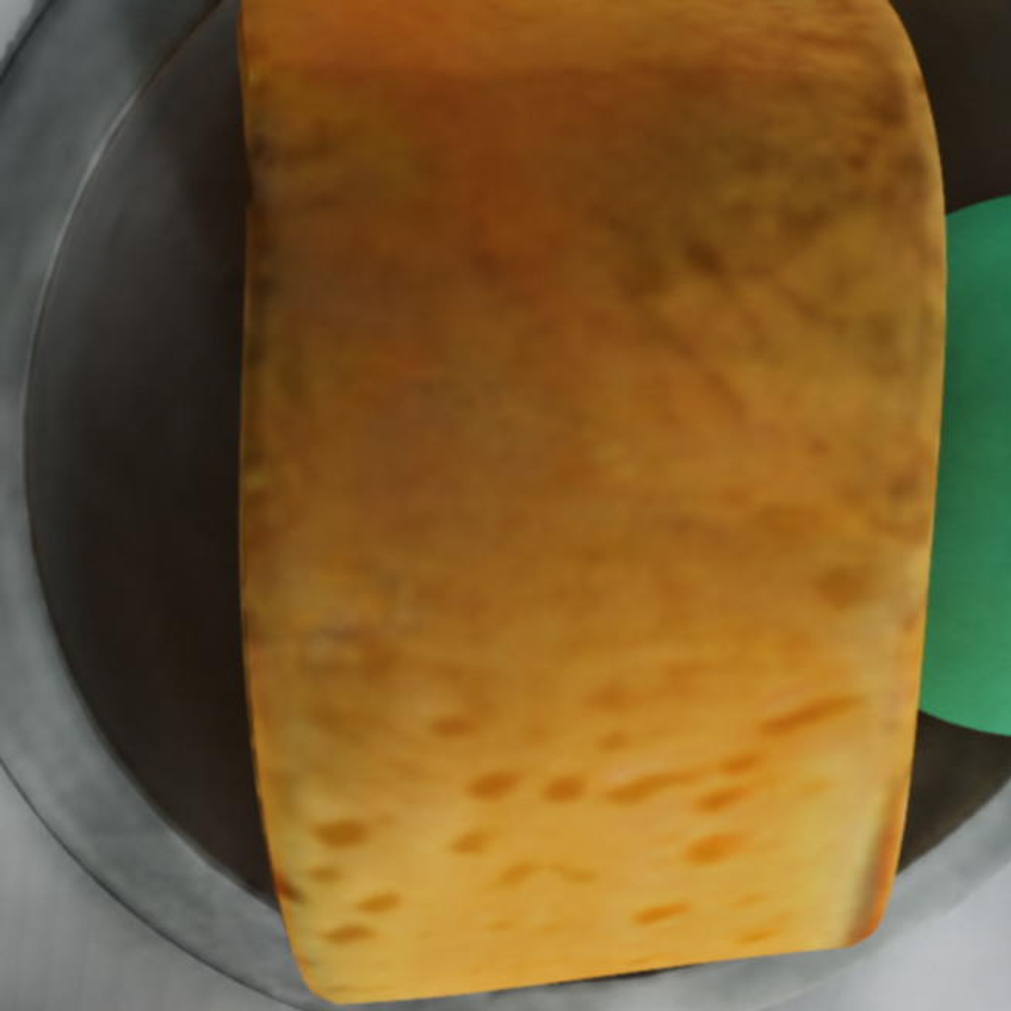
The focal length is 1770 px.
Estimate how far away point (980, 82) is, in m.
0.226
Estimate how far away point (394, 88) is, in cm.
14.9
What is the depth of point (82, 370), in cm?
20.9
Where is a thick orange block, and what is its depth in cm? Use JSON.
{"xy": [589, 359], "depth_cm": 14.2}
